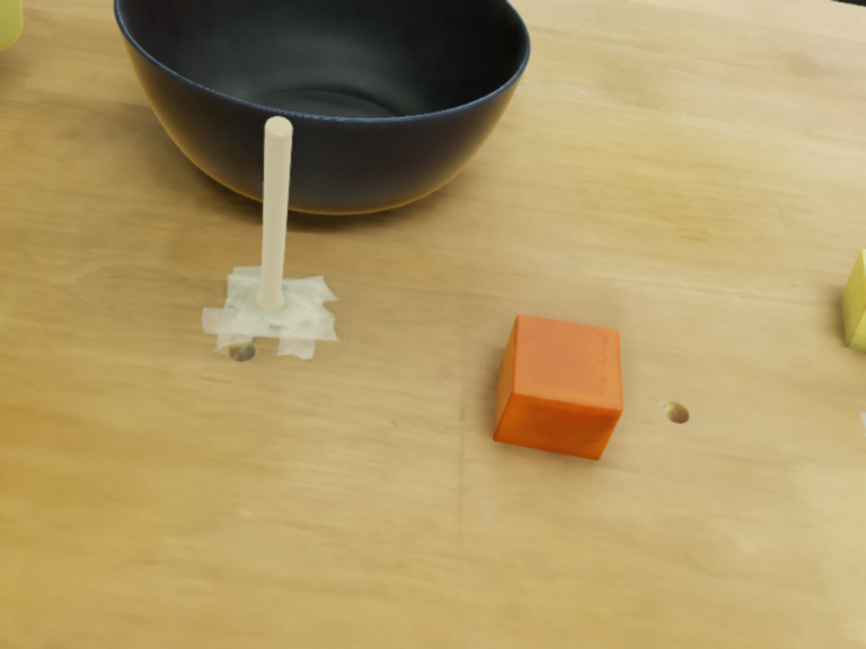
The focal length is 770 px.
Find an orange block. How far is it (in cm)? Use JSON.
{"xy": [550, 403], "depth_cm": 24.3}
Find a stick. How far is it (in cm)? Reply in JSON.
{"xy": [272, 176], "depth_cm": 21.7}
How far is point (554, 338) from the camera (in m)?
0.260
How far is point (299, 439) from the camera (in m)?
0.250
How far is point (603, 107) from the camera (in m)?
0.434
